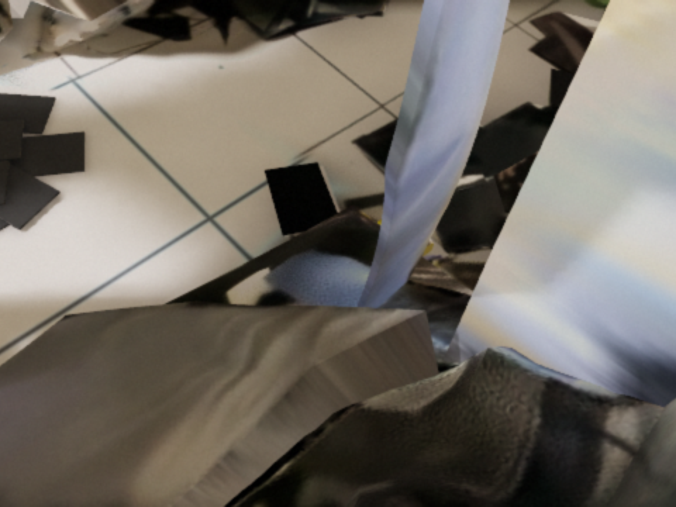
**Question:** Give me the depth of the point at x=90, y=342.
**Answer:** 523 mm

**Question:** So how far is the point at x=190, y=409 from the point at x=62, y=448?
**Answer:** 88 mm

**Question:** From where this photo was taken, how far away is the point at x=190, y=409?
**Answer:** 440 mm

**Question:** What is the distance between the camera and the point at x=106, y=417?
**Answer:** 449 mm

